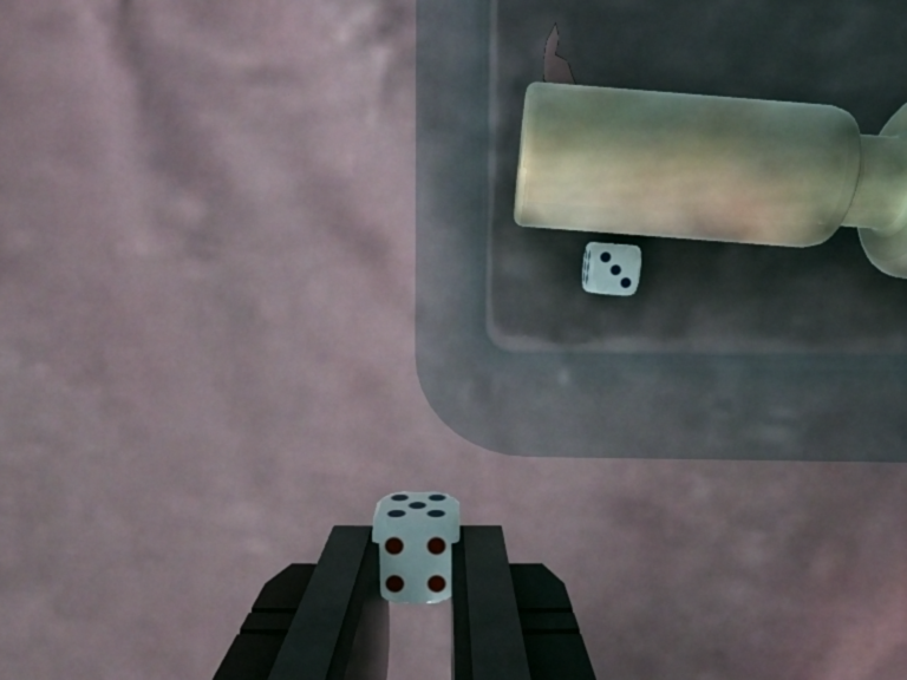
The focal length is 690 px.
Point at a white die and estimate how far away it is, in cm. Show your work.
Pixel: (413, 567)
Opposite edges: (415, 492), (415, 603)
Size in pixels = 603 − 492 = 111 px
True size ≈ 1.4 cm
Depth = focal length × true size ÷ size in pixels = 690 × 1.4 ÷ 111 = 8.7 cm
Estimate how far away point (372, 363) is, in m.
0.170
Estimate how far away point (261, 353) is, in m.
0.170
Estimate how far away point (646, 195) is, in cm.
13.2
